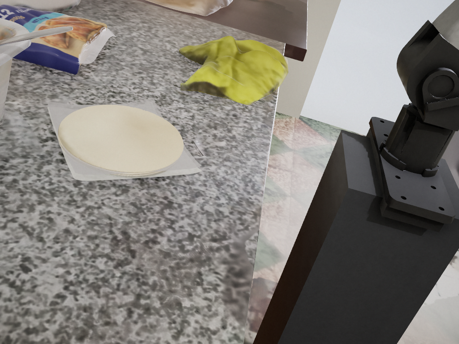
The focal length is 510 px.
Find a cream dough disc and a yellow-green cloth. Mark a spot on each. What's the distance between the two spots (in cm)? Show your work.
Cream dough disc: pixel (124, 134), depth ≈ 49.6 cm
Yellow-green cloth: pixel (249, 64), depth ≈ 69.7 cm
Gap across the image ≈ 17.1 cm
Depth gap = 69.7 - 49.6 = 20.1 cm
Total distance = √(gap across the image² + depth gap²) = √(17.1² + 20.1²) = 26.4 cm
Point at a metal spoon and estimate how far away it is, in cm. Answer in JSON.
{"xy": [50, 32], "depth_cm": 38.0}
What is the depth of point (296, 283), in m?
0.661
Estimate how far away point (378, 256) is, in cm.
58.0
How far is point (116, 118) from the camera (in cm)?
51.8
